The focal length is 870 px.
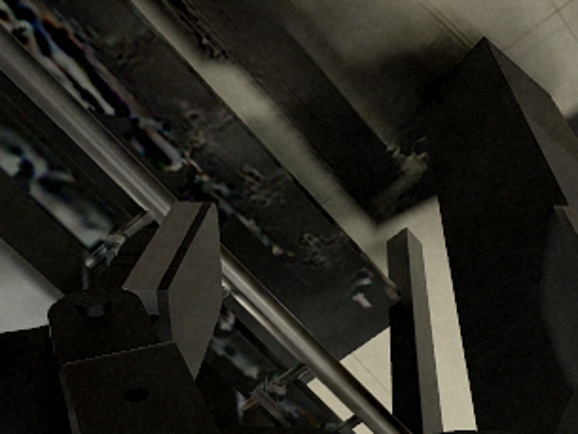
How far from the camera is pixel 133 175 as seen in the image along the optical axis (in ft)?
1.995

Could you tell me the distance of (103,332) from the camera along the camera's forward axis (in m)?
0.109

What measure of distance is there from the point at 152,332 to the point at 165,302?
14 mm

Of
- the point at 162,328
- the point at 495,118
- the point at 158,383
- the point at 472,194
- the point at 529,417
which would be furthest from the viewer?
the point at 495,118

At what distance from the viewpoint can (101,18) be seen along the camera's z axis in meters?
1.109

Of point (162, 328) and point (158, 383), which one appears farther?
point (162, 328)

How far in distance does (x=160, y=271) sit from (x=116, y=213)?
63.0 cm

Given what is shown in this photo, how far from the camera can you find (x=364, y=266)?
48.16 inches

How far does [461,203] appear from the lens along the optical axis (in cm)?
93.7

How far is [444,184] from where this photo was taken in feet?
3.353

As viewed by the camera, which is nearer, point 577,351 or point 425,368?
point 577,351

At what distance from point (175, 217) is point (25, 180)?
0.625m

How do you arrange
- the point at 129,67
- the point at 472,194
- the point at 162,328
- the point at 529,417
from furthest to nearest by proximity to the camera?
the point at 129,67 > the point at 472,194 > the point at 529,417 > the point at 162,328

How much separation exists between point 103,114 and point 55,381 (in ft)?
3.555

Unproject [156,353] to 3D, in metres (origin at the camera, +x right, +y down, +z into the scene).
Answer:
(-0.014, 0.015, 0.095)

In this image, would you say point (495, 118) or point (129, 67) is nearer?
point (495, 118)

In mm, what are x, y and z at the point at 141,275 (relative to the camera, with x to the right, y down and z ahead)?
(-21, 8, 126)

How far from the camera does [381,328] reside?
1.264 m

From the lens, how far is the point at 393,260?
1.367 metres

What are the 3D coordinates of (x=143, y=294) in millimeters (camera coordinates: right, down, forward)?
(-20, 11, 123)

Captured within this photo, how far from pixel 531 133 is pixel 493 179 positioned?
0.061m

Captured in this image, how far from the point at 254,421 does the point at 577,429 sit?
62.6 cm

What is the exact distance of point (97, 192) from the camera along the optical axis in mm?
740
